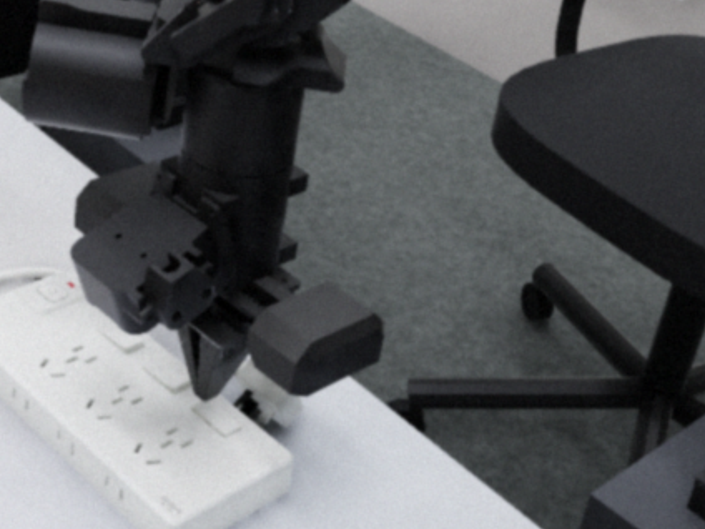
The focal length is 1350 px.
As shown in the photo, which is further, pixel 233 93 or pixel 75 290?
pixel 75 290

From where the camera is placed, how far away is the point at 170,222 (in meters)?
0.654

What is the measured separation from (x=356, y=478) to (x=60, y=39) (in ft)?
0.982

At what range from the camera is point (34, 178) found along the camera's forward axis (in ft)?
3.184

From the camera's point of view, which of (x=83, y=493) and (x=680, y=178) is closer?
(x=83, y=493)

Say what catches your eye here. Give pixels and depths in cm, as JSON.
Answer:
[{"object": "white power strip", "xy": [59, 350], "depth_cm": 77.9}]

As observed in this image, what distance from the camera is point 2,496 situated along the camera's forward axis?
0.714m

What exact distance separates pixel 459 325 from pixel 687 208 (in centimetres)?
64.7

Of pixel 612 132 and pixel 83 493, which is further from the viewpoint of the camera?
pixel 612 132

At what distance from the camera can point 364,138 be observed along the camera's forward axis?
2.367 meters

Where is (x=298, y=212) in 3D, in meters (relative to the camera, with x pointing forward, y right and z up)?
(2.140, -0.086, 0.083)

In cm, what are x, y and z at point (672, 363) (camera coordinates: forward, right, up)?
(163.7, 38.5, -11.9)

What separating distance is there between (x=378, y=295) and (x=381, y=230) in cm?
17.7

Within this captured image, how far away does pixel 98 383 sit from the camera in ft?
2.494

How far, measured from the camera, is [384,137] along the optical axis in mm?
2382

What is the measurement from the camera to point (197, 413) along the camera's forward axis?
751 mm

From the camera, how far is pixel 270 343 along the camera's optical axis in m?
0.644

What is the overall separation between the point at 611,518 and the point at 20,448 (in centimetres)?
33.5
